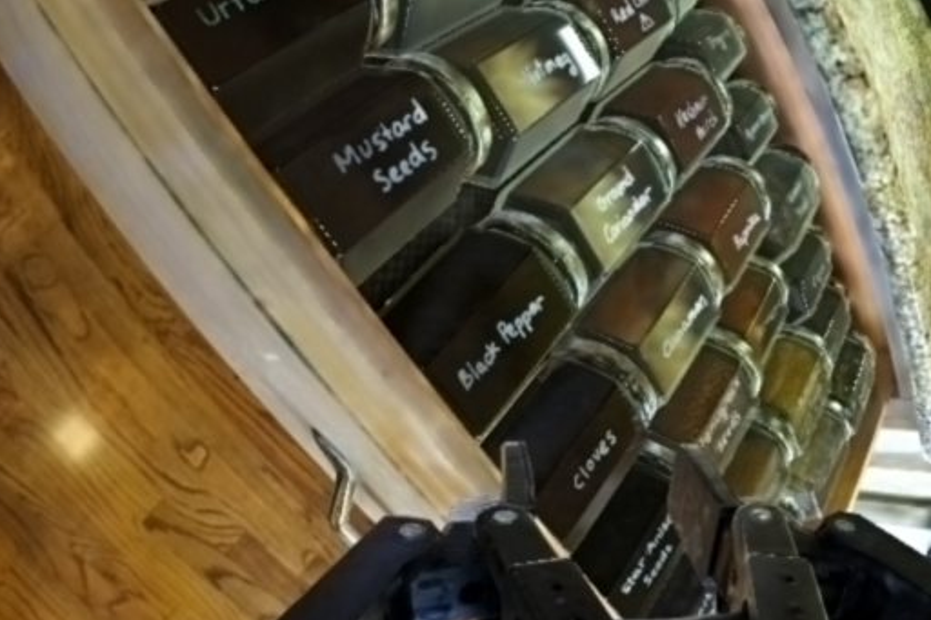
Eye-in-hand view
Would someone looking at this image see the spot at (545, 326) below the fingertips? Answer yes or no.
No.
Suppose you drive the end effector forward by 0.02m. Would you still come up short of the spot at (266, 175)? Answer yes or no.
yes
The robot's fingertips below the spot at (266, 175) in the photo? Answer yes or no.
Yes.
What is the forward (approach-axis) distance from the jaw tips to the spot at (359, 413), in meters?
I'd say 0.024m.
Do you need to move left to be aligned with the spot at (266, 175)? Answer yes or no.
yes
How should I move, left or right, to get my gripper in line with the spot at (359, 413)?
Pretty sure it's left.
